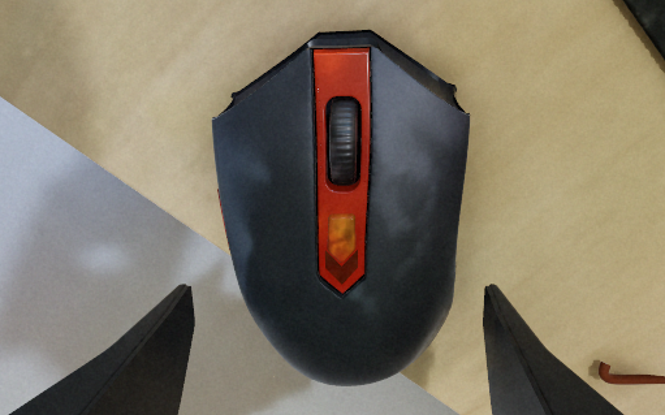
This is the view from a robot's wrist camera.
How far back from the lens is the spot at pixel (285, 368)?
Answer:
approximately 65.2 cm
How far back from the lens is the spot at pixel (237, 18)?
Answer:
approximately 13.9 cm
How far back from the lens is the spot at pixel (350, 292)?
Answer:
approximately 13.5 cm
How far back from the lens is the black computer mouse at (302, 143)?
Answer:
approximately 12.7 cm
